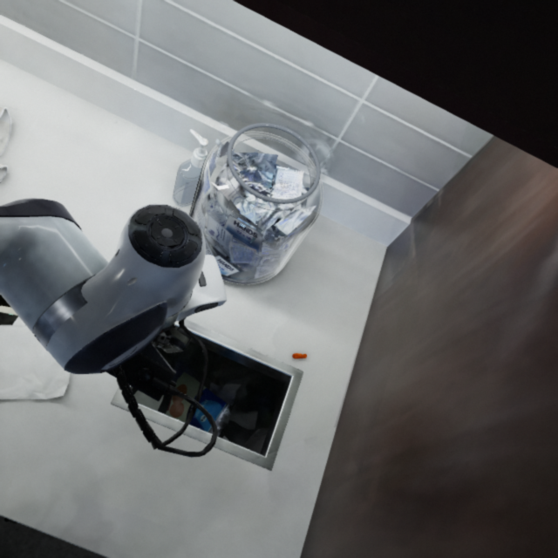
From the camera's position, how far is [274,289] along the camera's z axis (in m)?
1.049

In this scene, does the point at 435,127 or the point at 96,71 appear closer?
the point at 435,127

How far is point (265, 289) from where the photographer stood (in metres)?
1.044

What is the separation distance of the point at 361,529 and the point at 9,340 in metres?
0.611

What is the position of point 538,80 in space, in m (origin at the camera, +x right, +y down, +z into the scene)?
(0.206, -0.157, 0.424)

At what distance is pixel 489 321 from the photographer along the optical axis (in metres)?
0.626

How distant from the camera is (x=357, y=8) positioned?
423 millimetres

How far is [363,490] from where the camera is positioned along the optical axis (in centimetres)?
74.7

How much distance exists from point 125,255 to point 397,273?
26.31 inches

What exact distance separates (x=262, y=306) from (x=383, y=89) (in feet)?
1.451

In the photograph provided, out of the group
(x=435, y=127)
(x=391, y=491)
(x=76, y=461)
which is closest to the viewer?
(x=391, y=491)

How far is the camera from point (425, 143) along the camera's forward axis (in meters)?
0.936

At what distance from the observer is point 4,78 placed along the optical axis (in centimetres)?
107.2

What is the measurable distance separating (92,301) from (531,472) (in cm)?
40.5

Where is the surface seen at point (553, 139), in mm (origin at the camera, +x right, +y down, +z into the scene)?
(237, -121, 462)

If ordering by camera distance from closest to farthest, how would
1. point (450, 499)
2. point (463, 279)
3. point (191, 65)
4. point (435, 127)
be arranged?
1. point (450, 499)
2. point (463, 279)
3. point (435, 127)
4. point (191, 65)

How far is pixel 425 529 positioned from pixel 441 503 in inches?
1.33

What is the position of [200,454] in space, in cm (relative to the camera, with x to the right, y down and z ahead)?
(-8.6, 19.2, 58.4)

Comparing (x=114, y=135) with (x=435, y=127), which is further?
(x=114, y=135)

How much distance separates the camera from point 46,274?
47.4cm

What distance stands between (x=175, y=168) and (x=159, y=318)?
0.653m

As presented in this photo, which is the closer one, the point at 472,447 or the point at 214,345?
the point at 472,447

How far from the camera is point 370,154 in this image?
99.8 centimetres
